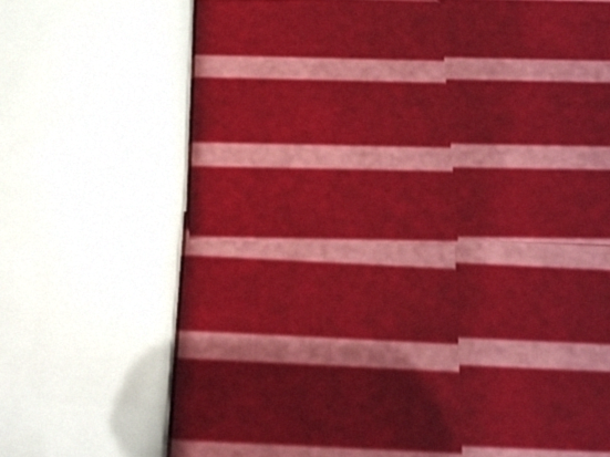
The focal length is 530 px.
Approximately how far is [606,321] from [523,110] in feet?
0.198

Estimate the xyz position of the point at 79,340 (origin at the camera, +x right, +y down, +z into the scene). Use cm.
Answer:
(-5.9, 2.9, 13.1)

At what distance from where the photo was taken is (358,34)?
0.155m

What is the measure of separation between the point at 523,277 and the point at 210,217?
0.083m

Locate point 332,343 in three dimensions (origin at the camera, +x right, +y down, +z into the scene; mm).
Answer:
(6, 29, 136)

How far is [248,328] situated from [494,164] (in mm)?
81

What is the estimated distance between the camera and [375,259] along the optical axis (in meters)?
0.142

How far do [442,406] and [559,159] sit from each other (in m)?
0.075

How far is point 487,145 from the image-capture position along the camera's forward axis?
15.4 centimetres

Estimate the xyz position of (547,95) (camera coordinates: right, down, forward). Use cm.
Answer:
(6.7, -3.8, 16.0)

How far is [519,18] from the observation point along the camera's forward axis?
6.44 inches

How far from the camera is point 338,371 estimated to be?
13.5cm

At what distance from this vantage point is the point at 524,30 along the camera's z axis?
163 mm

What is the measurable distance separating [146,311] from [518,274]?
98 mm

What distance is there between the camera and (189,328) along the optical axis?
132 millimetres

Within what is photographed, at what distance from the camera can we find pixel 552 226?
15.2cm

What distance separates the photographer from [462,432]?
13.7 centimetres

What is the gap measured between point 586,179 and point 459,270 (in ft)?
0.147
